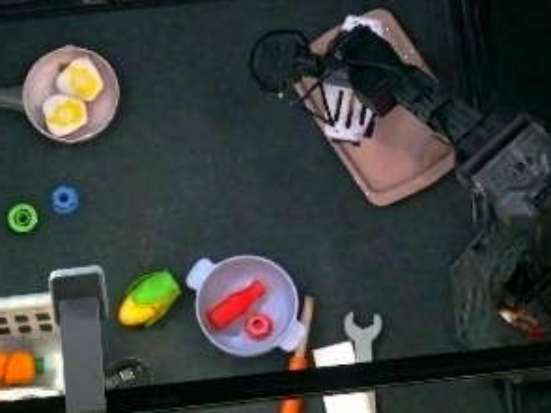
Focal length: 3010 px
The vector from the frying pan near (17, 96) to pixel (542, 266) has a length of 0.69 meters.
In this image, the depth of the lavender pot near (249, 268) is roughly 3.59 meters.
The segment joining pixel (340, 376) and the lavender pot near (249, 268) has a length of 1.33 meters.
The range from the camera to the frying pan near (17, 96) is 3.64 meters.
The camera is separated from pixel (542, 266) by 3.39 meters.
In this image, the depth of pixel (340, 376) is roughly 2.27 meters.
